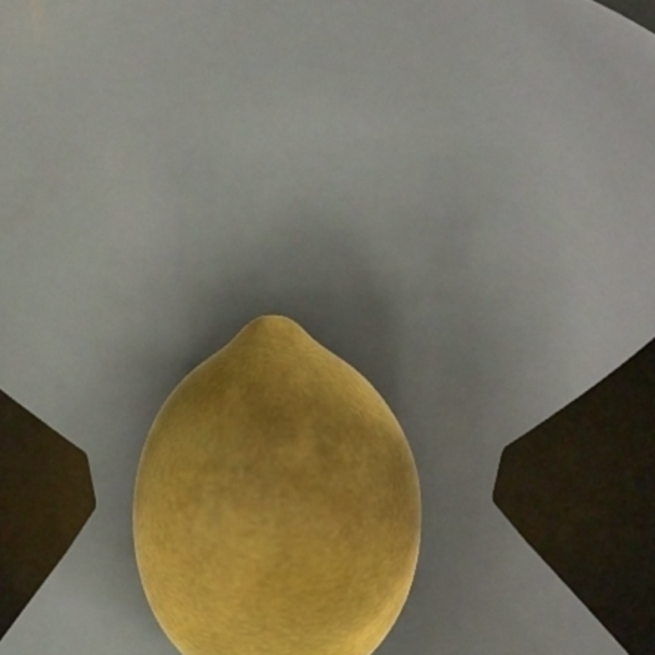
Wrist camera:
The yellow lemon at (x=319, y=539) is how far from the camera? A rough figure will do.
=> 6 cm
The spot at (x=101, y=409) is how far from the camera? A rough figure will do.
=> 11 cm
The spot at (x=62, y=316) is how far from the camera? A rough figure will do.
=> 12 cm
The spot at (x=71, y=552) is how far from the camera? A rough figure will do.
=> 10 cm
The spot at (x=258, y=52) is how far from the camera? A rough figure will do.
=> 14 cm
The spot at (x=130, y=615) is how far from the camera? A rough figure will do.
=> 10 cm
